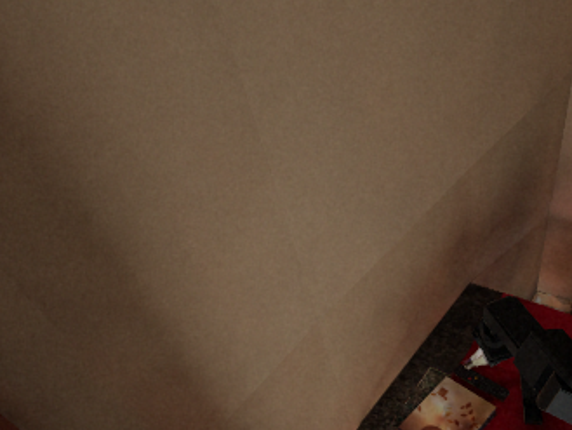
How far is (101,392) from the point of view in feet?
1.844

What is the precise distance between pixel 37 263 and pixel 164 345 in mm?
197

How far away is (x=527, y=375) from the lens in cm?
78.1

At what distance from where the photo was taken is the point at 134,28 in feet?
1.777

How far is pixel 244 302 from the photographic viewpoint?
28.14 inches

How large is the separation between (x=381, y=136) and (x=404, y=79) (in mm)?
120

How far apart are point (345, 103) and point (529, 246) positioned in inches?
58.04

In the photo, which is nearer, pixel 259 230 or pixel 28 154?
pixel 28 154

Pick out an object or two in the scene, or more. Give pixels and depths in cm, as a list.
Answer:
- magazine (465, 409): 103.7 cm

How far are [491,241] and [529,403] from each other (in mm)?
641

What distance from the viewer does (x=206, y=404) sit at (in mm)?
689

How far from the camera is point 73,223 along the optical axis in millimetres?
518

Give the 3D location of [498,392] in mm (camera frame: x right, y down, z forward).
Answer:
(582, 486, 1044)

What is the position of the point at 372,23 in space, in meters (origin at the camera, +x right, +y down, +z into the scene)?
(0.160, -0.304, 0.813)

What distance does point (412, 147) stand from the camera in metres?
0.988

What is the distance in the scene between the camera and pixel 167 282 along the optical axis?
1.999 feet
